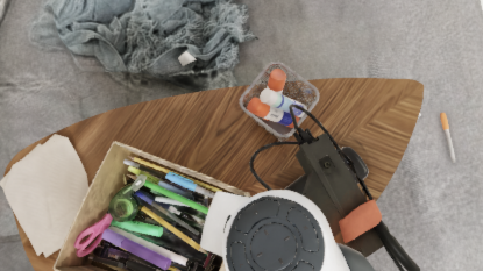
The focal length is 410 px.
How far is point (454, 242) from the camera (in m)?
1.101
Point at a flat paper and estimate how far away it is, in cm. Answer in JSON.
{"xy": [52, 187], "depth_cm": 72.3}
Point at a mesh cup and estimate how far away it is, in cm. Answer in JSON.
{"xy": [282, 132], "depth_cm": 71.9}
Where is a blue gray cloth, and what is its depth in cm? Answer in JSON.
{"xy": [189, 28], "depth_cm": 121.7}
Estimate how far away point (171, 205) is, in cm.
66.4
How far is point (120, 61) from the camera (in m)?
1.227
